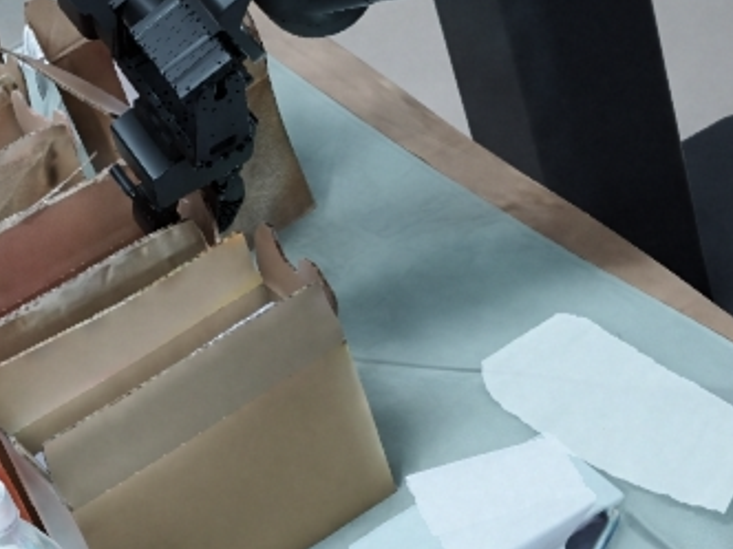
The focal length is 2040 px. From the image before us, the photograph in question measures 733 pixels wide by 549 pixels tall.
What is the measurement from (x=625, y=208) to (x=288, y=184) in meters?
0.31

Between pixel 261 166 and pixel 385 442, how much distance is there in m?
0.33

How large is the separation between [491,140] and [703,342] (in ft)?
1.46

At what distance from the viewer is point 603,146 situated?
69.81 inches

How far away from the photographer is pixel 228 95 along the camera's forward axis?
1.26 metres

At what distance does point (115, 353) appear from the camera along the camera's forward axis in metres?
1.38

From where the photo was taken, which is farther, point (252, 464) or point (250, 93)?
point (250, 93)

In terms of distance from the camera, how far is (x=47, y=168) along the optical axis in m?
1.59

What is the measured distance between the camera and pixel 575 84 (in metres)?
1.73

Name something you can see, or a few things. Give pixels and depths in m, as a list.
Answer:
- white sheet [656, 413]: 1.408 m

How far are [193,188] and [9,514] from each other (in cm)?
30.1

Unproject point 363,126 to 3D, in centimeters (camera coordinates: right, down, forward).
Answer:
(-0.3, -13.3, 184.4)

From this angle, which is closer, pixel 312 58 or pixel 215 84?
pixel 215 84

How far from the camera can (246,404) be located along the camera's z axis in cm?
132.2

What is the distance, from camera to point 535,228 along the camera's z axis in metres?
1.64

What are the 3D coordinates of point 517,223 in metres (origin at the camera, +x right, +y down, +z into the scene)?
(0.123, -0.041, 1.654)

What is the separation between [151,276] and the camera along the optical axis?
1.42 metres

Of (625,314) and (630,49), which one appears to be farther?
(630,49)
